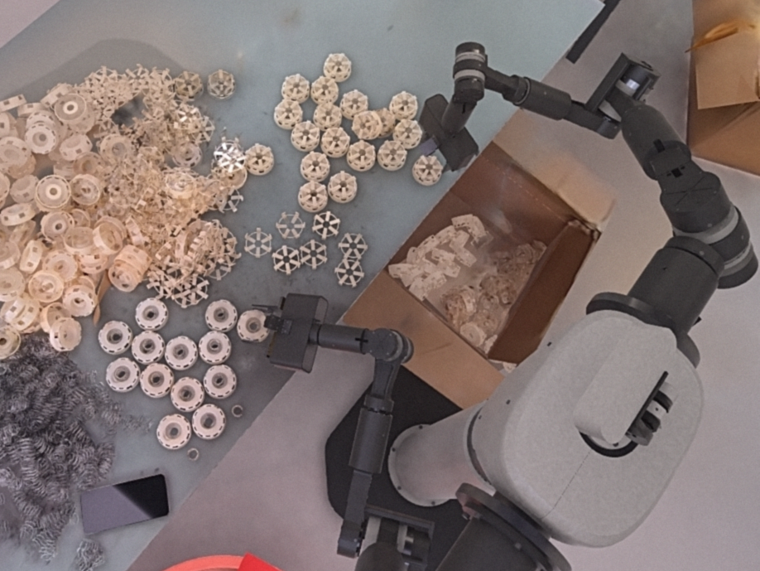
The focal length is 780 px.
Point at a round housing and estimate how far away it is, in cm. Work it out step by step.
Location: (63, 195)
Edge pixels: (36, 191), (70, 191)
Apparent size = 70 - 36 = 34 px
Physical size ≈ 6.7 cm
Distance from the camera = focal length * physical size / apparent size = 780 * 6.7 / 34 = 153.7 cm
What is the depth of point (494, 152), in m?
2.195
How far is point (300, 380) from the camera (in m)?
2.254
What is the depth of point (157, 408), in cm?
155.2
